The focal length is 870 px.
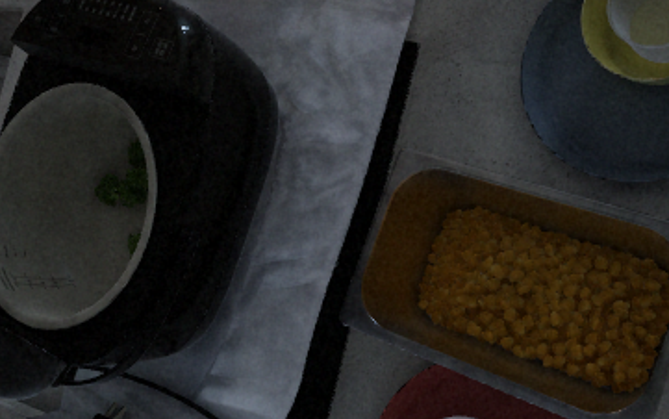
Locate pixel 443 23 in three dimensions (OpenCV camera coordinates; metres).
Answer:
(0.106, -0.180, 0.849)

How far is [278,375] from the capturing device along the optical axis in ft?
2.797

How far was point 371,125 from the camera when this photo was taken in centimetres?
85.7

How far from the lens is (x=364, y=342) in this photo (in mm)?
823

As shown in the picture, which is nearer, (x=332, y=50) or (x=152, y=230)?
(x=152, y=230)

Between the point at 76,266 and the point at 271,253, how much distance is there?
213 millimetres

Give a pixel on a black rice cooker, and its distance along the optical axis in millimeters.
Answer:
(214, 208), 790 millimeters

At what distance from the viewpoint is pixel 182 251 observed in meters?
0.750

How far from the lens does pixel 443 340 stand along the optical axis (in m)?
0.727

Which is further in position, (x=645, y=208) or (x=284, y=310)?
(x=284, y=310)

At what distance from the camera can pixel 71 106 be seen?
84.8cm

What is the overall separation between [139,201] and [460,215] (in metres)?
0.335

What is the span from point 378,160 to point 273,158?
12.2 cm

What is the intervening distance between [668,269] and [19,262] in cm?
61.1

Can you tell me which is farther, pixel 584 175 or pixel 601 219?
pixel 584 175

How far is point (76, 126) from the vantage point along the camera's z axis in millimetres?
887

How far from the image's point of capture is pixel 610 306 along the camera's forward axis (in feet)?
2.322

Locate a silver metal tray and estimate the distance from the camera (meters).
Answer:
(399,241), 0.753 meters

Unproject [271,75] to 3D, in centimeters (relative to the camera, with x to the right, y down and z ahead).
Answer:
(-6.7, -14.3, 92.8)
